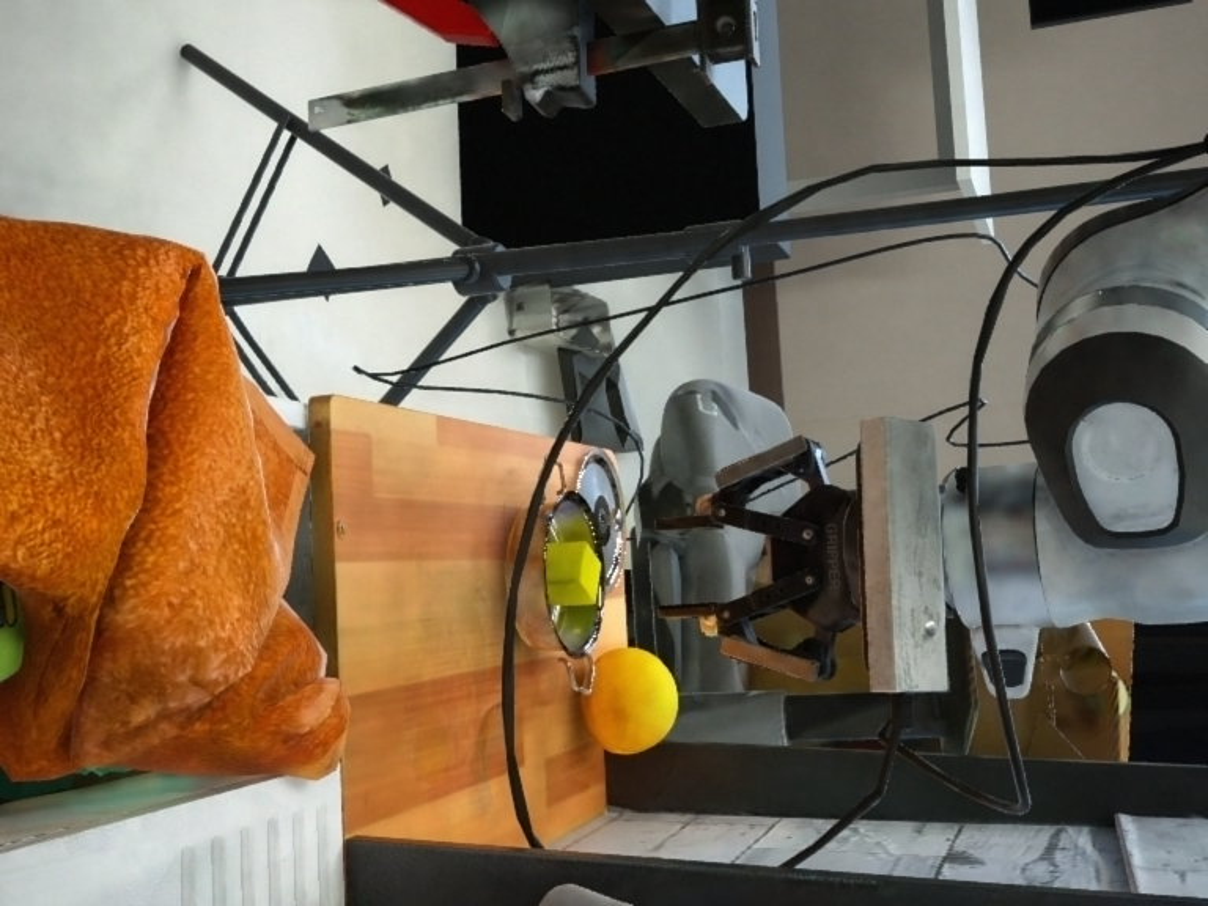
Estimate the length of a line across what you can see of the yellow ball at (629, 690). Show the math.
Physical size ≈ 6.6 cm
Endpoints: (629, 648), (629, 753)
Size in pixels = 753 - 648 = 105 px
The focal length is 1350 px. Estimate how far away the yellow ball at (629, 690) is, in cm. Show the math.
Distance from the camera = focal length * physical size / size in pixels = 1350 * 6.6 / 105 = 84.9 cm
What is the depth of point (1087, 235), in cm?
69.9
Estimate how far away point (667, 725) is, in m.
0.860
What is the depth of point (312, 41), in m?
1.739
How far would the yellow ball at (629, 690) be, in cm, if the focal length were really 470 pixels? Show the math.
Distance from the camera = focal length * physical size / size in pixels = 470 * 6.6 / 105 = 29.5 cm
